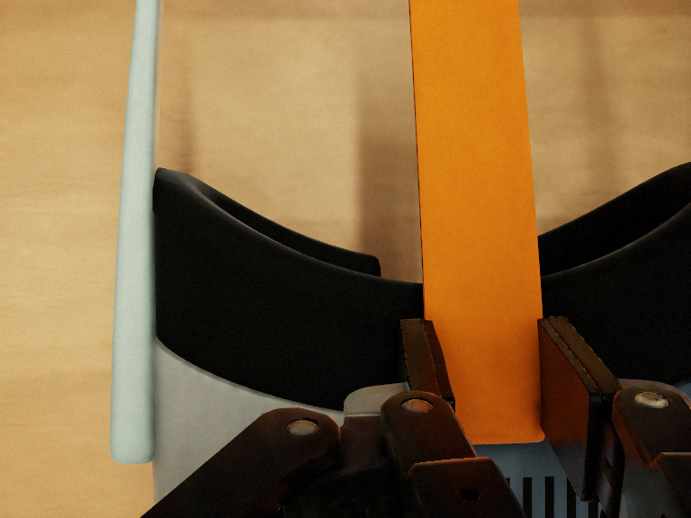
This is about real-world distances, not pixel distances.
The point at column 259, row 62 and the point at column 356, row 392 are 19.3 centimetres apart.
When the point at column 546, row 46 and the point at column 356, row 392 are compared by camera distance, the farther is the point at column 546, row 46.
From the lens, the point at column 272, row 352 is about 17.7 centimetres away.
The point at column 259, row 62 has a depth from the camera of 30.0 centimetres.
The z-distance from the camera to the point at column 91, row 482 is 30.9 centimetres.
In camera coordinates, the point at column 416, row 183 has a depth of 30.3 centimetres.
